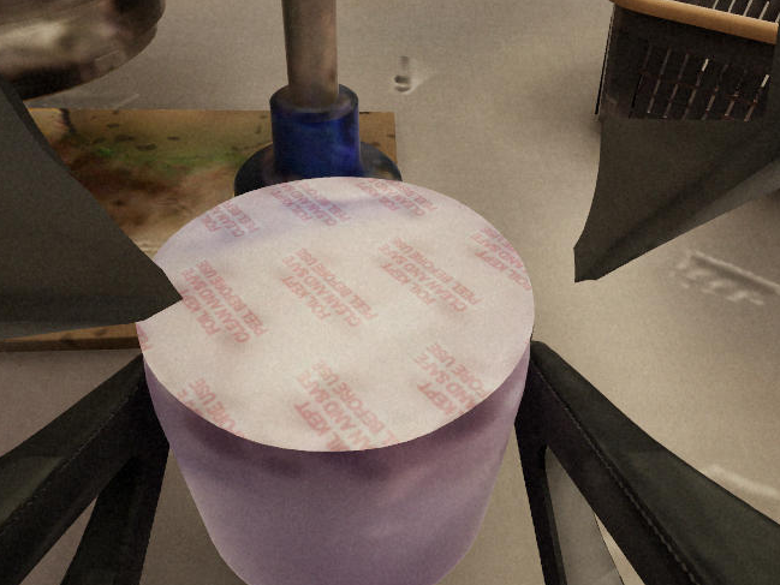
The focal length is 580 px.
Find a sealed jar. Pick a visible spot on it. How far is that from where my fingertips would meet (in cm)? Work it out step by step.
Where the fingertips would meet: pixel (343, 369), depth ≈ 11.1 cm
Sealed jar: pixel (297, 467), depth ≈ 7.2 cm
Ahead = object depth - fingertip depth = 7.2 - 11.1 = -3.9 cm
Right of the fingertips ≈ -0.4 cm
Down from the fingertips ≈ 0.8 cm
Straight-line distance = sqrt(ahead^2 + right^2 + down^2) = sqrt((-3.9)^2 + (-0.4)^2 + 0.8^2) = 4.0 cm
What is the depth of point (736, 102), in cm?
29.3
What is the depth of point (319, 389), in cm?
7.6
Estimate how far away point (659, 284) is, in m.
0.250
